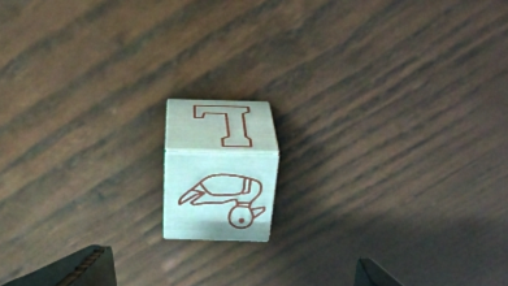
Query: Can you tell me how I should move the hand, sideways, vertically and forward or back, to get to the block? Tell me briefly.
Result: Travel 0.2 cm to the left, 0.9 cm up and 3.9 cm forward.
